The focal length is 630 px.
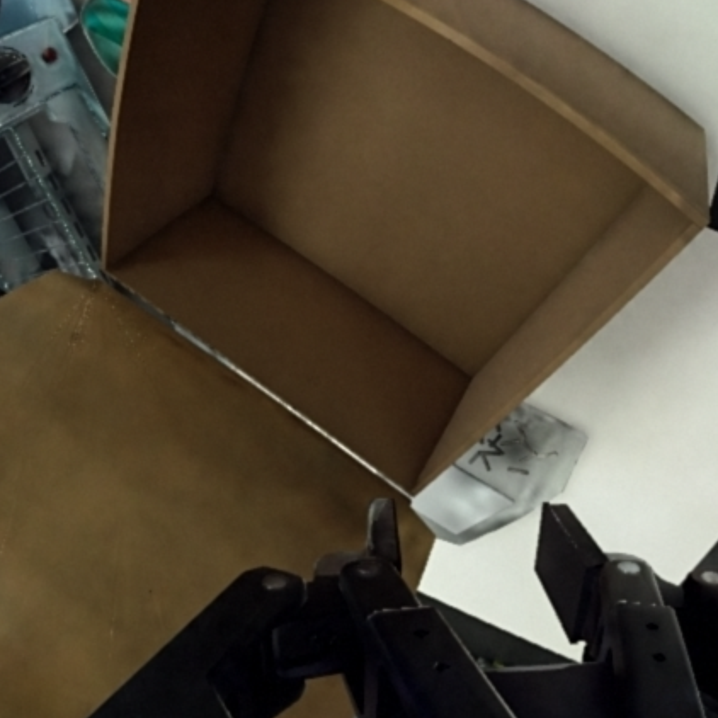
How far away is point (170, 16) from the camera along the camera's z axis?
25.8 cm

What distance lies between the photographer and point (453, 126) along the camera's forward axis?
1.057ft

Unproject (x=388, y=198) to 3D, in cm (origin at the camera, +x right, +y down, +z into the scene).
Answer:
(1.8, -9.7, 37.2)

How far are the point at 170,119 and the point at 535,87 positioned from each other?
216 mm

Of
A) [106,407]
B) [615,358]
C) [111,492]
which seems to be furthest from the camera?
[615,358]

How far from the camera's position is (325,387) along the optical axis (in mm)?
376

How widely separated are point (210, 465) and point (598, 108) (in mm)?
230

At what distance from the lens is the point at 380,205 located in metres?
0.38

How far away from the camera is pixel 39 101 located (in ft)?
1.18

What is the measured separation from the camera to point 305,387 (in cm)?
37.0

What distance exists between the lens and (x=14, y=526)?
228 mm

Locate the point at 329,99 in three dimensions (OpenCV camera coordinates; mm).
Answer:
(-17, -152, 346)

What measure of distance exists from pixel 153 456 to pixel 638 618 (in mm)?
242

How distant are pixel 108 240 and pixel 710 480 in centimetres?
41.5

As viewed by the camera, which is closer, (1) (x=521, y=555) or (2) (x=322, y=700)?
(2) (x=322, y=700)

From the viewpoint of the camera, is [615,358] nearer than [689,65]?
No

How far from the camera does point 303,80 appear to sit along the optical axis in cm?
34.6
